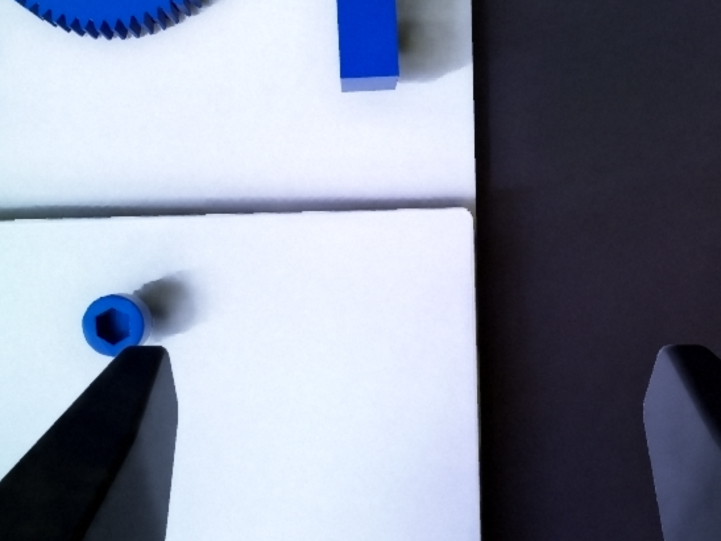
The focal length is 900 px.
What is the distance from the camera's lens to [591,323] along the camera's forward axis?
0.216 meters

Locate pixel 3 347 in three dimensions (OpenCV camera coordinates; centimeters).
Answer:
(-7.8, 1.7, 19.5)

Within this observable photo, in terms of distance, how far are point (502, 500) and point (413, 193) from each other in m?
0.077

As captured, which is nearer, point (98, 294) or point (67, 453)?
point (67, 453)

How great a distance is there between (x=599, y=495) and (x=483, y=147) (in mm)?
88

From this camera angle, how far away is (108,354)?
181 mm

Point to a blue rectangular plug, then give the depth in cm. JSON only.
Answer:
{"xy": [378, 67], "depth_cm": 18.2}

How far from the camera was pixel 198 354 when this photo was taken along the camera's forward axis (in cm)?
19.6

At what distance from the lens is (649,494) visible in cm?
21.7

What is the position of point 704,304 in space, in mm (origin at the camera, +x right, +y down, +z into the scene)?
(82, 8, 216)

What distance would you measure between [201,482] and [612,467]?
9.8 centimetres

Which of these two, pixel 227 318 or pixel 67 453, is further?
pixel 227 318

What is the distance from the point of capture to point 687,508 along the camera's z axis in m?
0.083

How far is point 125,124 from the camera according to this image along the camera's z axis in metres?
0.208

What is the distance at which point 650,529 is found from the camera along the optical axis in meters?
0.217

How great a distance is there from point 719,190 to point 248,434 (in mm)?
124

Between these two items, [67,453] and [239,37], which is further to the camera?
[239,37]

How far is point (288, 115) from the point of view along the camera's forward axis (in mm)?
208
